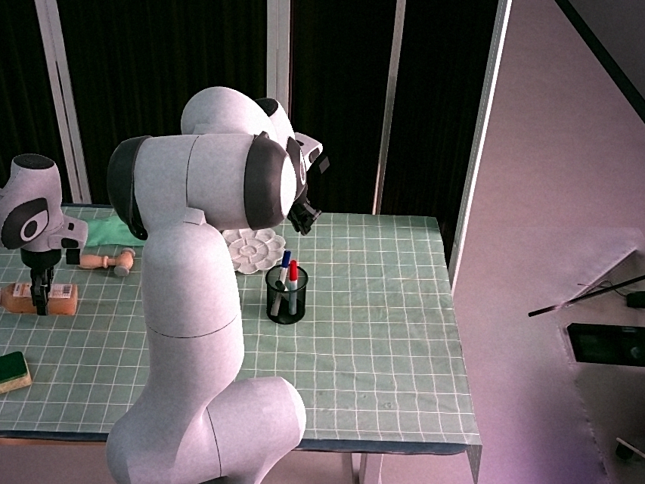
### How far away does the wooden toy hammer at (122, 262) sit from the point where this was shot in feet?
5.6

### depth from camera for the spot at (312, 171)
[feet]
7.0

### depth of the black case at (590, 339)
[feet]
8.6

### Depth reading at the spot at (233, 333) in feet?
2.8

